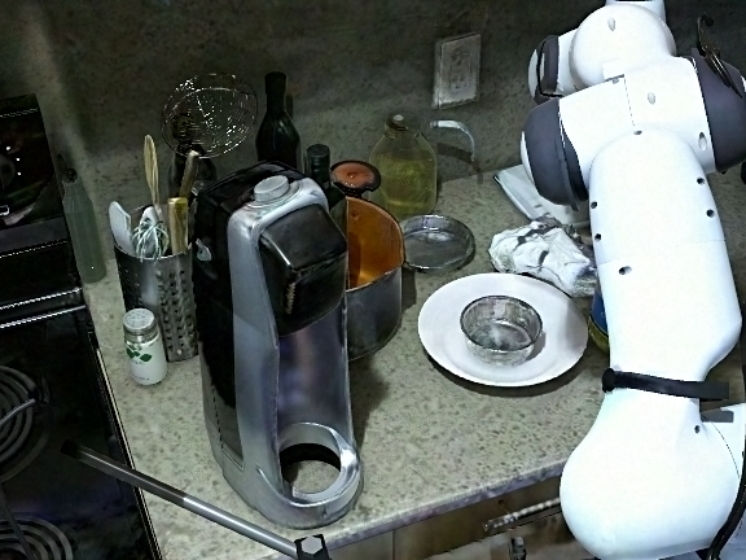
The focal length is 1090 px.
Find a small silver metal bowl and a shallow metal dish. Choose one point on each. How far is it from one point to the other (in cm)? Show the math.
Small silver metal bowl: at (500, 338), depth ≈ 151.6 cm
Shallow metal dish: at (450, 243), depth ≈ 169.2 cm
Difference in the image plane ≈ 15.2 cm
Depth difference = 169.2 - 151.6 = 17.6 cm
Distance = sqrt(difference in the image plane^2 + depth difference^2) = sqrt(15.2^2 + 17.6^2) = 23.3 cm
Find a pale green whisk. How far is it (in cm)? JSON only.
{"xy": [161, 254], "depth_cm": 139.4}
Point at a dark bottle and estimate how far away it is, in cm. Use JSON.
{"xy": [280, 131], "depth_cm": 156.4}
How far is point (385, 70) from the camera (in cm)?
164.6
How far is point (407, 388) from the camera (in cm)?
145.0
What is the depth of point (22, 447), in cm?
131.5
